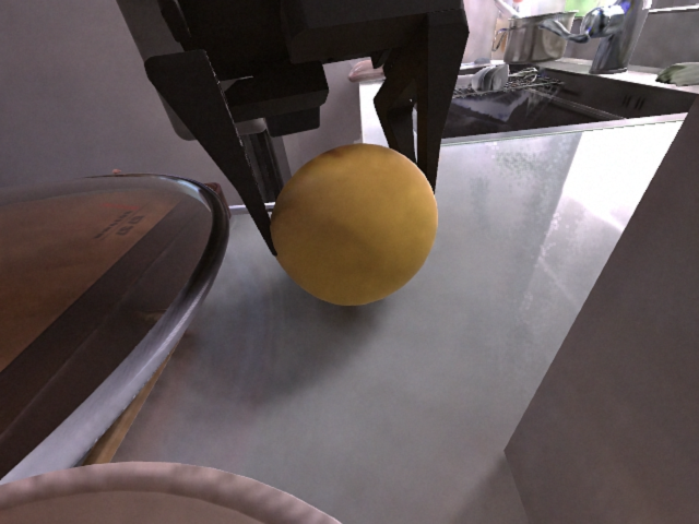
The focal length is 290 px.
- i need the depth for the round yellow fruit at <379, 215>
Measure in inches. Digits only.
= 4.1
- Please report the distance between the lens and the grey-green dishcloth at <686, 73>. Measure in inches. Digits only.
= 17.1
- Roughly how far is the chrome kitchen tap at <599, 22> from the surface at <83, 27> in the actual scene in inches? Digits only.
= 53.8
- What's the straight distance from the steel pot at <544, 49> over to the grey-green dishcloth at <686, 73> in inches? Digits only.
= 15.7
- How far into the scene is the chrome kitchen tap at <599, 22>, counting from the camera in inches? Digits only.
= 20.2
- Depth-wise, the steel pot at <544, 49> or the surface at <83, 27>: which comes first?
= steel pot at <544, 49>
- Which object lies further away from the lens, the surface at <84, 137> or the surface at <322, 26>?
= surface at <84, 137>
